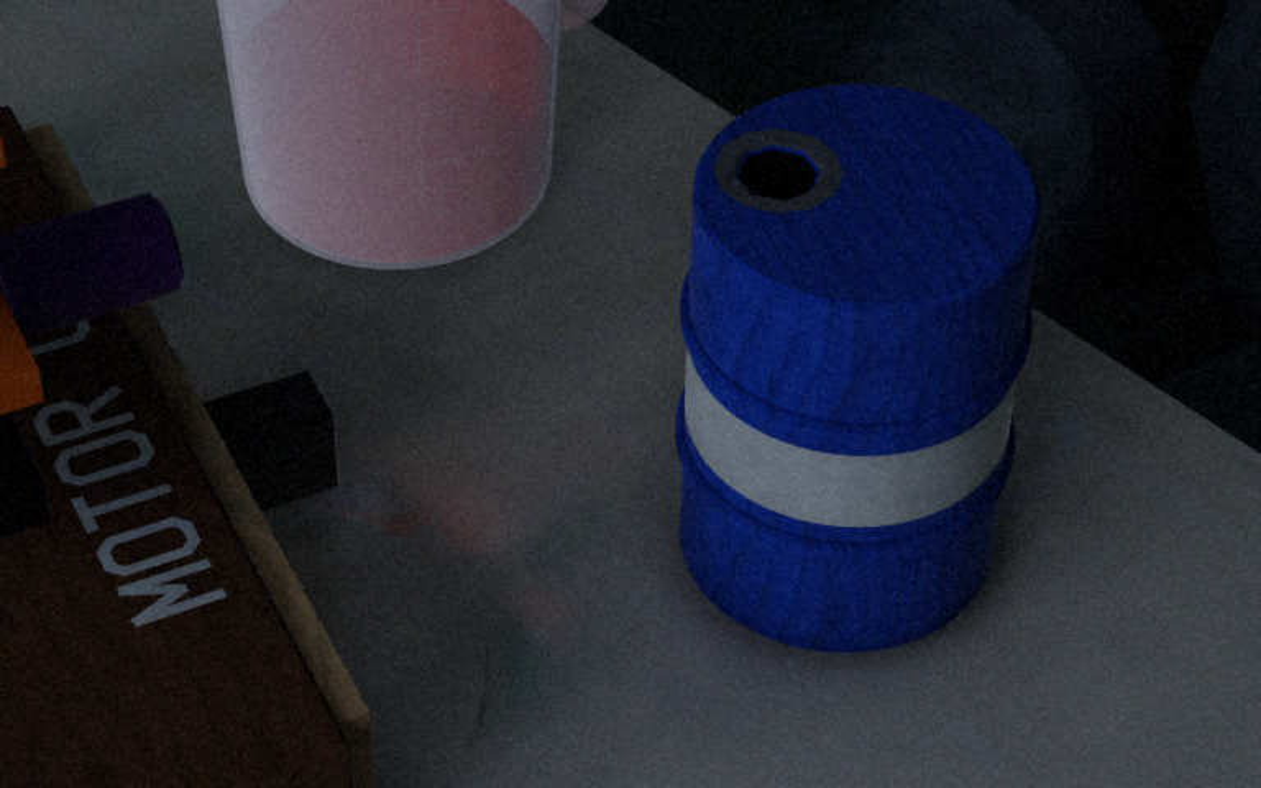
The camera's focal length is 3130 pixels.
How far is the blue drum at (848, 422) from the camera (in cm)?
57.4
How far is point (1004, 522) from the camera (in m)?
0.61
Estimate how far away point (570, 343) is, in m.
0.64
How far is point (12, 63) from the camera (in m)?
0.70
